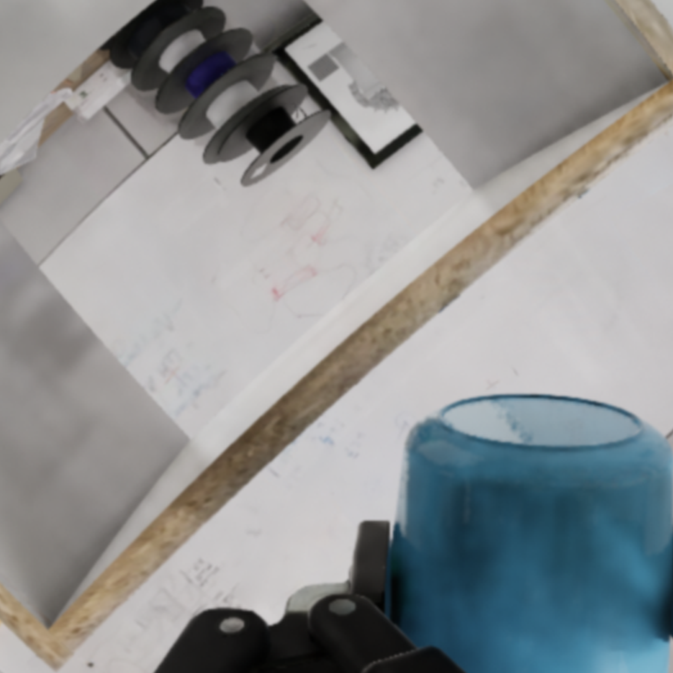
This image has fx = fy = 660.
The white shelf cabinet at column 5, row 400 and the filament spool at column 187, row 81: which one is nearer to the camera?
The white shelf cabinet

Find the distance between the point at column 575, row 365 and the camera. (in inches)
Approx. 53.3in

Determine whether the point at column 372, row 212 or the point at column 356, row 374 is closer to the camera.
The point at column 356, row 374

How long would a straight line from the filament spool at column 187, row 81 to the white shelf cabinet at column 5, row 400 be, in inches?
Approx. 35.6in

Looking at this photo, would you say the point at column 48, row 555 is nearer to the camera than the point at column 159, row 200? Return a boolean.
True

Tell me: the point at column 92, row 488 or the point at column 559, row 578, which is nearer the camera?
The point at column 559, row 578

